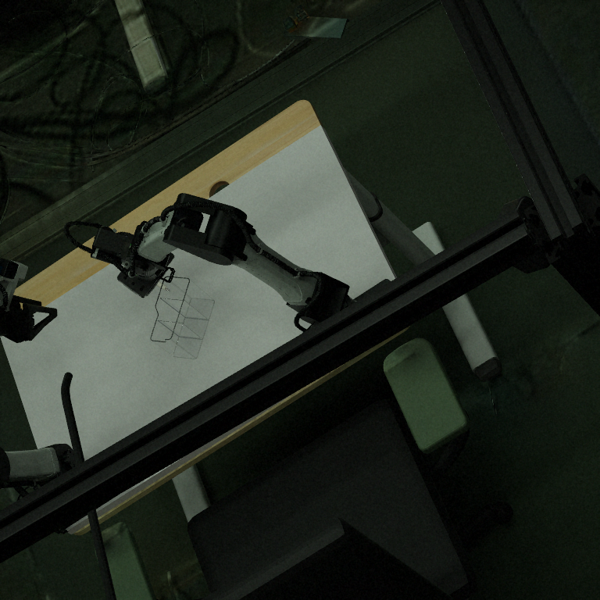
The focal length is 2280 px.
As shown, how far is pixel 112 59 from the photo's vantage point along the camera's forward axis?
575.9 centimetres

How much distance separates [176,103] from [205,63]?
12.1 cm

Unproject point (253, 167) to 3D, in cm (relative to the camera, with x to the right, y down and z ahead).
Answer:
(-9.3, -26.5, 456.0)

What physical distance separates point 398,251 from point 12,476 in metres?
1.305

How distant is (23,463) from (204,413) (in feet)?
5.309

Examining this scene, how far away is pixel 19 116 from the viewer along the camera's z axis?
5838 millimetres

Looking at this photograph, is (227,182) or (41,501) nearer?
(41,501)

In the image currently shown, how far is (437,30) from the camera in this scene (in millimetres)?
5295

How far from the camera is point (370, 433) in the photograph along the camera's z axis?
439.3cm

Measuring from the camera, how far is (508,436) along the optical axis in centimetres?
476.0

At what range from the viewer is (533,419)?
4.748 meters

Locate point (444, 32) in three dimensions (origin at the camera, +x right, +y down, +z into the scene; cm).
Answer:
(33.4, -61.9, 528.2)

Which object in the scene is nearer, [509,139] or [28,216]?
[509,139]

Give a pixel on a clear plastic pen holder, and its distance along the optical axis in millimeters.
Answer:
(176, 334), 4340 millimeters

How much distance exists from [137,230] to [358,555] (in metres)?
0.783

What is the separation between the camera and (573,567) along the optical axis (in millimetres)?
4564

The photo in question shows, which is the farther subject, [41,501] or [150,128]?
[150,128]

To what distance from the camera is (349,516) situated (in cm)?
433.9
